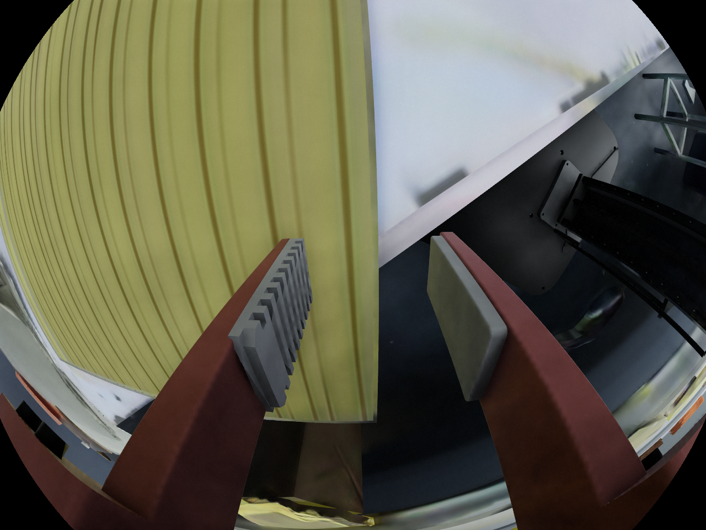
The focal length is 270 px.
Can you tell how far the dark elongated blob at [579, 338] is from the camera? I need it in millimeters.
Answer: 1042 mm
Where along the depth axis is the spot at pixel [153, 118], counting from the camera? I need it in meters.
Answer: 0.076 m
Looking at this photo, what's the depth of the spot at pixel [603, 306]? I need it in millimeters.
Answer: 974 mm
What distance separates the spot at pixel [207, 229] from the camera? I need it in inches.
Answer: 3.9 in
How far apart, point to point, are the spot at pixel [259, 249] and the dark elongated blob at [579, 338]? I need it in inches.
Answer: 64.7 in
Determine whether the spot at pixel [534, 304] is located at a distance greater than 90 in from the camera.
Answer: no
